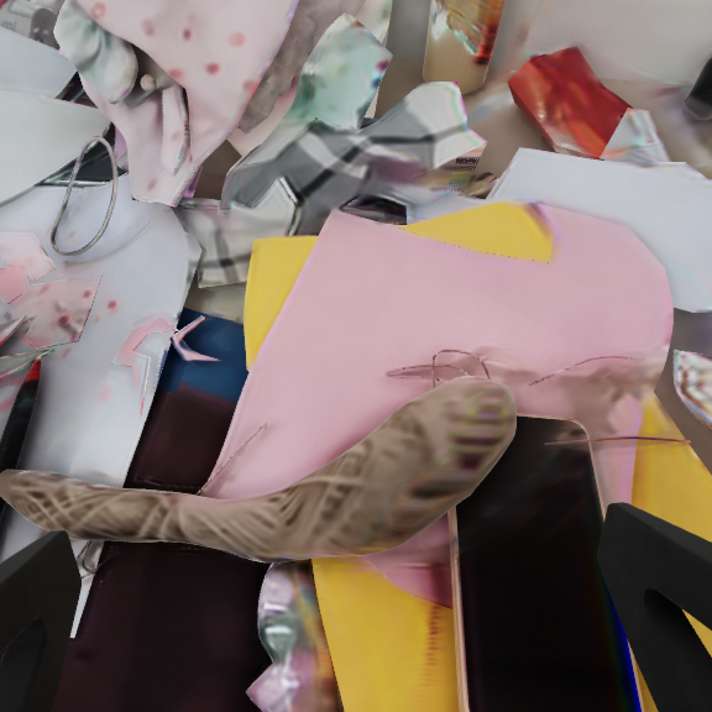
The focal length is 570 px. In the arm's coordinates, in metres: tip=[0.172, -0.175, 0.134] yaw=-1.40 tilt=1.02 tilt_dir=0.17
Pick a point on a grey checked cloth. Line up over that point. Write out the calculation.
Grey checked cloth: pixel (309, 182)
Spot straight below the gripper: (333, 636)
Offset right in the image ~ 0.001 m
Offset up in the image ~ 0.278 m
Image right, in the arm's axes = (cos(yaw), sin(yaw)) = (cos(-1.40), sin(-1.40)) = (0.170, -0.985)
Image up, in the arm's axes = (-sin(yaw), cos(yaw)) = (0.985, 0.170)
Move = offset right * image right + offset up * image up = 0.001 * (0.170, -0.985) + 0.278 * (0.985, 0.170) = (0.274, 0.046) m
New position = tip + move = (0.172, -0.175) + (0.274, 0.046) = (0.446, -0.129) m
Distance to move = sqrt(0.274**2 + 0.046**2) = 0.278 m
Lined up already (within 0.02 m)? 0.278 >= 0.02, so no
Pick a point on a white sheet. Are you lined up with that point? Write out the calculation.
White sheet: pixel (85, 383)
Spot straight below the gripper: (333, 636)
Offset right in the image ~ -0.137 m
Offset up in the image ~ 0.142 m
Image right, in the arm's axes = (cos(yaw), sin(yaw)) = (cos(-1.40), sin(-1.40)) = (0.170, -0.985)
Image up, in the arm's axes = (-sin(yaw), cos(yaw)) = (0.985, 0.170)
Move = offset right * image right + offset up * image up = -0.137 * (0.170, -0.985) + 0.142 * (0.985, 0.170) = (0.117, 0.159) m
New position = tip + move = (0.172, -0.175) + (0.117, 0.159) = (0.289, -0.016) m
Distance to move = sqrt(0.117**2 + 0.159**2) = 0.197 m
Lined up (within 0.02 m)? 0.197 >= 0.02, so no
